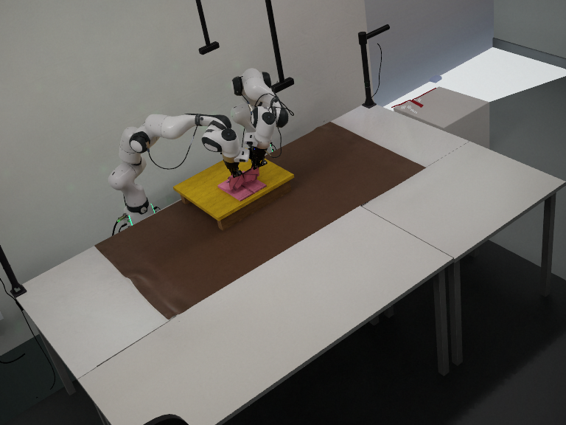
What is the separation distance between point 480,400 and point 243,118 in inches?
78.07

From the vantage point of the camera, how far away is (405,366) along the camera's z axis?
395.8 centimetres

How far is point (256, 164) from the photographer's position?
3882 mm

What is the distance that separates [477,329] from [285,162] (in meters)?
1.395

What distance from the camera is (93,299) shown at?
3.611 m

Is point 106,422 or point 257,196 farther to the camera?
point 257,196

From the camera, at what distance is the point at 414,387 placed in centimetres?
384.0

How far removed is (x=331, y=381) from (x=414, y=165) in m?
1.226

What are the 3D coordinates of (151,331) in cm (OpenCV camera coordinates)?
(-58.2, 52.6, 337.0)

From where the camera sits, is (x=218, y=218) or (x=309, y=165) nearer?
(x=218, y=218)

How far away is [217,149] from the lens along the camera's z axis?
360.9 cm

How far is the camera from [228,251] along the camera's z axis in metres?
3.747

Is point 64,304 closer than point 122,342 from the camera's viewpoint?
No

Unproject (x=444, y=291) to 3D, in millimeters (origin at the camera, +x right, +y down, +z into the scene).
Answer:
(754, 366, 3553)

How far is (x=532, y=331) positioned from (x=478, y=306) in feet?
1.077

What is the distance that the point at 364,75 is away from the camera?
4584 mm

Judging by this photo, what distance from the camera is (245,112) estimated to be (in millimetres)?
4348
